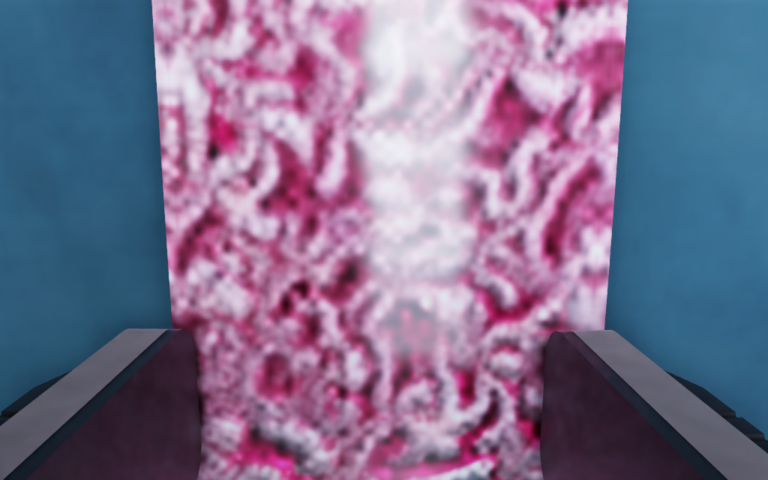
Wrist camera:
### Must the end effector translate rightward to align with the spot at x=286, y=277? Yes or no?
no

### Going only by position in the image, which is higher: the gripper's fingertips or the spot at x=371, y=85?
the spot at x=371, y=85

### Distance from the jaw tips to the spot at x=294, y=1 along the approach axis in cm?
approximately 0.8 cm

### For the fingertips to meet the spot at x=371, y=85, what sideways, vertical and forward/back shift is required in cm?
0.0 cm right, 4.0 cm up, 0.7 cm forward

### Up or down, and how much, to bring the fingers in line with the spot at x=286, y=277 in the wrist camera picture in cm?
1.6 cm up

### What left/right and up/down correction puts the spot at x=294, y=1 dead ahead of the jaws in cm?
0.9 cm left, 4.9 cm up

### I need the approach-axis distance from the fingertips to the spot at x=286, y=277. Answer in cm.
approximately 0.7 cm

